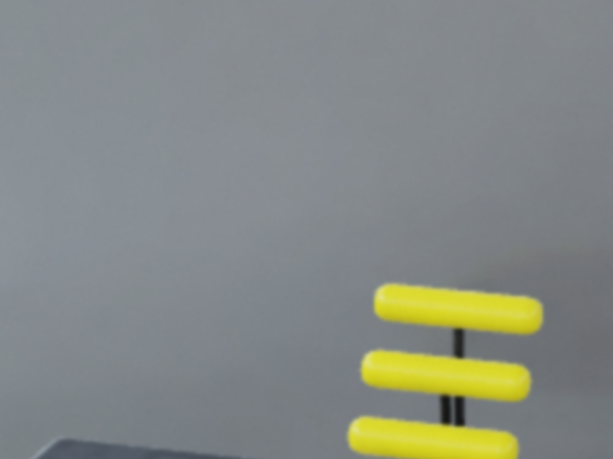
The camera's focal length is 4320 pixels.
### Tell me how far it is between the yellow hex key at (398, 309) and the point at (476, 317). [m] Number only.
0.04

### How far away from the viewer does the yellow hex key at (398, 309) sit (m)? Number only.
2.33

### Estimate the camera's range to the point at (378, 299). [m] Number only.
2.34

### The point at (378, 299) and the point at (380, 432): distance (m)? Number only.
0.08

